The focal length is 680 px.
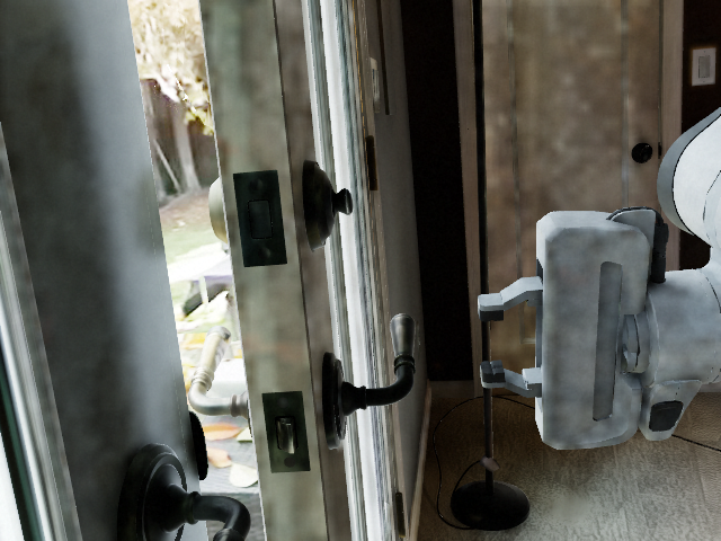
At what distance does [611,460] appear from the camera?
2.08 meters

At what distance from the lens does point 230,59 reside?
1.240 ft

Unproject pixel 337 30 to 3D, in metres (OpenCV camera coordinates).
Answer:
(-0.033, -0.339, 0.957)

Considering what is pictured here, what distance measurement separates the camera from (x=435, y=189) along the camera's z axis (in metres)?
2.46

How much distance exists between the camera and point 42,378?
28.8 cm

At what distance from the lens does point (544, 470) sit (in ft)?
6.74

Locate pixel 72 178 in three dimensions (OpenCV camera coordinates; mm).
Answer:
(-133, -43, 313)

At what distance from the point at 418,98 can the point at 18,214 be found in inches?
87.78

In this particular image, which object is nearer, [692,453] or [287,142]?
[287,142]

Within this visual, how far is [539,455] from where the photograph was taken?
7.035 ft

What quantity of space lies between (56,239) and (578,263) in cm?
34.3

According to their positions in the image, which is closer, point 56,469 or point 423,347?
point 56,469

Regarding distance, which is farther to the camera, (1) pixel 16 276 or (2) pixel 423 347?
(2) pixel 423 347

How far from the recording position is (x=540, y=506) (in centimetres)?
187.2

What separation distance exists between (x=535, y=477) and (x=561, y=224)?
172.0 centimetres

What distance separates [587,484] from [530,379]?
160.4cm

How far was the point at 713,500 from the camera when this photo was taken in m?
1.83

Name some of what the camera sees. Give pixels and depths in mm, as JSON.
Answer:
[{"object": "glass door", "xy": [274, 200], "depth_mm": 395}, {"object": "floor lamp", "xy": [492, 498], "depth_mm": 1851}]
